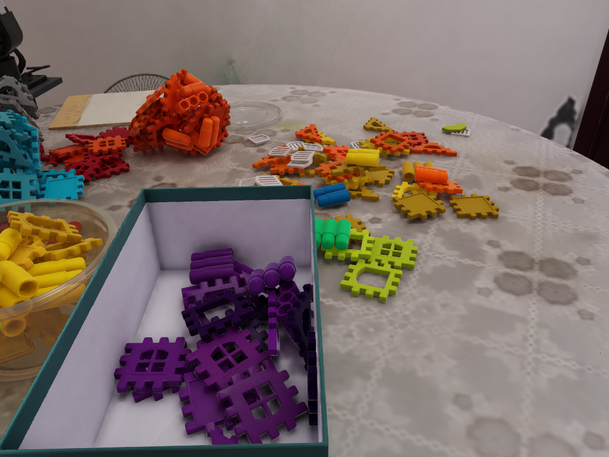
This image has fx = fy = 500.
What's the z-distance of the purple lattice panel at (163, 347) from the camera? 41.8 centimetres
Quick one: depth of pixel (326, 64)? 203.7 centimetres
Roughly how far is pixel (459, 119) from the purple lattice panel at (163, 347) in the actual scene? 69.3 centimetres
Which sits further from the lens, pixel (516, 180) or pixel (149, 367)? pixel (516, 180)
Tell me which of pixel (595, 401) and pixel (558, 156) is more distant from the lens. pixel (558, 156)
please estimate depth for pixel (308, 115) 93.8 centimetres
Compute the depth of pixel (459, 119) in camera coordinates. 90.5 centimetres
